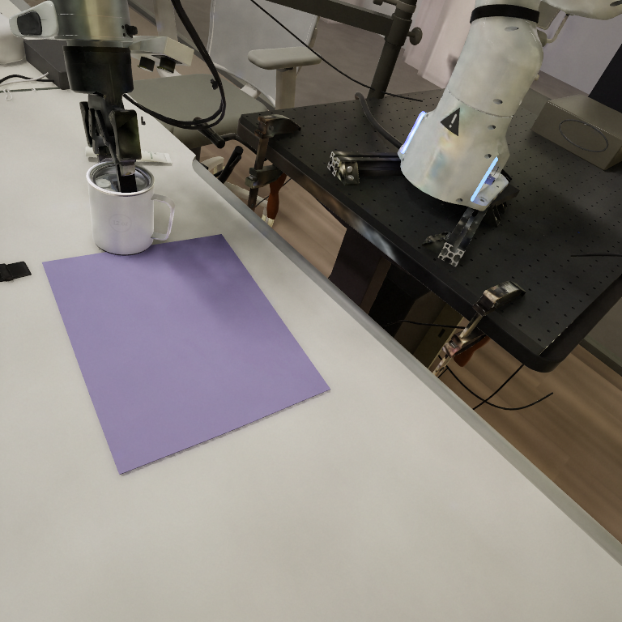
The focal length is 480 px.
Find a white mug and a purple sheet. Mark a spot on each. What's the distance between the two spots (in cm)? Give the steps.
White mug: pixel (125, 236), depth ≈ 66.4 cm
Purple sheet: pixel (198, 311), depth ≈ 64.8 cm
Difference across the image ≈ 14.7 cm
Depth difference = 66.4 − 64.8 = 1.6 cm
Distance = √(difference across the image² + depth difference²) = √(14.7² + 1.6²) = 14.8 cm
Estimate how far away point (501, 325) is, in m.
0.655
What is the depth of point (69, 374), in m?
0.538
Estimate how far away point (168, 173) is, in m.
0.867
